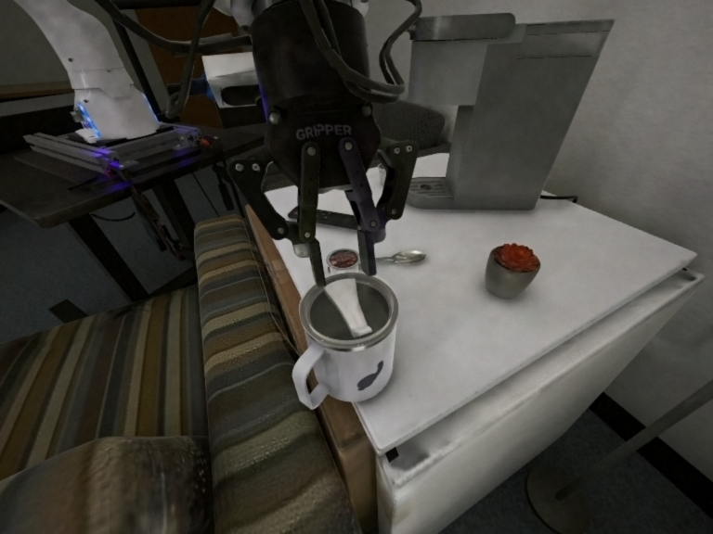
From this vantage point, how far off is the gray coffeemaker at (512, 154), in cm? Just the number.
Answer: 49.4
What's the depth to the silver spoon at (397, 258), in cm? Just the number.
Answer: 45.7
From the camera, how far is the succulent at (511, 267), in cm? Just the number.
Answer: 35.7
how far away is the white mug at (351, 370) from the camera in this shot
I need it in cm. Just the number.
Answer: 24.0
